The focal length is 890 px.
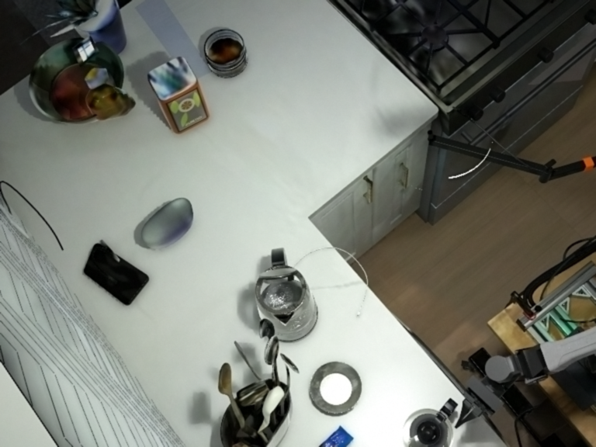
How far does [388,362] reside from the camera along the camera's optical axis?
2.333m

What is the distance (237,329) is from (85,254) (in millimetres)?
487

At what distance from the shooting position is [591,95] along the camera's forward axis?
357.0 centimetres

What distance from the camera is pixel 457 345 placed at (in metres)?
3.254

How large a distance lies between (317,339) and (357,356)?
0.375 ft

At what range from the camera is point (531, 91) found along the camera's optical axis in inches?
108.55

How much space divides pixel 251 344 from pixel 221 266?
236 millimetres

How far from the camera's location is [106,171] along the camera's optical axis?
2.589 meters

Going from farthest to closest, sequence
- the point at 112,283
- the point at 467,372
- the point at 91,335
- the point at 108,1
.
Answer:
1. the point at 467,372
2. the point at 108,1
3. the point at 112,283
4. the point at 91,335

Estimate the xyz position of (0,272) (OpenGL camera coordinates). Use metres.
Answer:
(-0.499, -0.081, -1.495)

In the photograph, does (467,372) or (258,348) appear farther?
(467,372)

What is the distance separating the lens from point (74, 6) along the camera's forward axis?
249.8 centimetres

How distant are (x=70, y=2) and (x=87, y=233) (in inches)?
25.44

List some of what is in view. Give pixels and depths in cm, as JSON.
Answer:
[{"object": "black rectangular slab", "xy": [125, 288], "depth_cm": 244.2}, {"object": "glass coffee pot", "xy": [424, 423], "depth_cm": 217.5}, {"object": "potted plant", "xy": [97, 17], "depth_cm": 259.2}, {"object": "electric kettle", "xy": [275, 303], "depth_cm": 232.9}, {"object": "orange container", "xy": [190, 109], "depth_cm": 251.5}]

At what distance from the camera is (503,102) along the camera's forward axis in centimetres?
278.8

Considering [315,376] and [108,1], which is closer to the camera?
[315,376]

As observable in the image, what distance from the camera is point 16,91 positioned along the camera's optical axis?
2.708 meters

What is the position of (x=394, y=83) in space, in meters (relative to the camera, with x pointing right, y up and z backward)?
(0.284, 0.412, -2.622)
